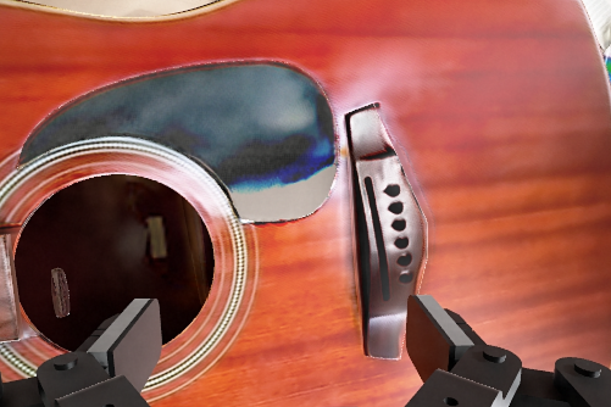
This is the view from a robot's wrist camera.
Q: Tell me the distance from the camera to the point at 531,201. Reply in plain English.
A: Close to 29 centimetres.
Q: Say how the jaws should travel, in their own frame, to arrive at the point at 59,152. Reply in plain English.
A: To get to the point at 59,152: 12 centimetres to the left, 5 centimetres up and 8 centimetres forward.
Q: Camera view: the point at 531,201 left or right of the gripper? Reply in plain English.
A: Right for the point at 531,201.
